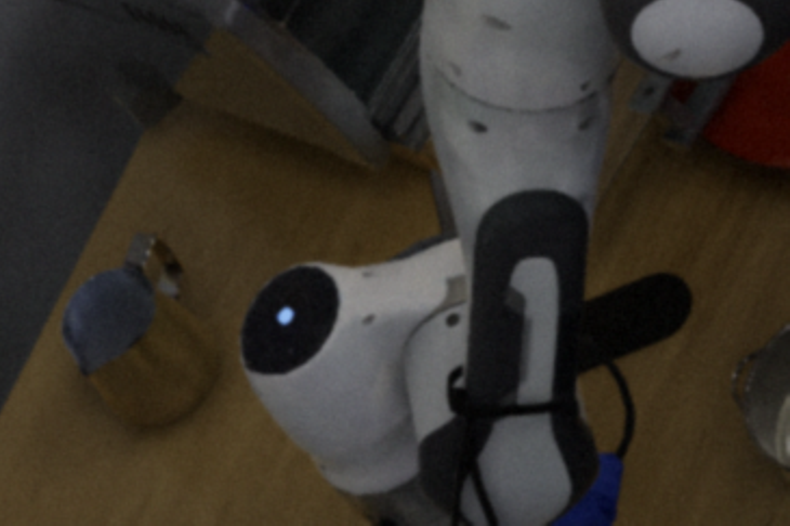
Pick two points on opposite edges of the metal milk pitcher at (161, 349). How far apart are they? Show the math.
Physical size ≈ 10.8 cm
Edge pixels: (93, 275), (205, 398)
Apparent size = √((205 - 93)² + (398 - 275)²) = 166 px
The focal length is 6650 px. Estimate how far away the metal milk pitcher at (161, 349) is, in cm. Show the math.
Distance = focal length × physical size / apparent size = 6650 × 10.8 / 166 = 432.7 cm
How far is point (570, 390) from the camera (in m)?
3.656
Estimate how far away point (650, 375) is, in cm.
414.8
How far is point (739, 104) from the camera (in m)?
4.205
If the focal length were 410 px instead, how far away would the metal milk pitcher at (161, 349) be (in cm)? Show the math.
Distance = focal length × physical size / apparent size = 410 × 10.8 / 166 = 26.7 cm
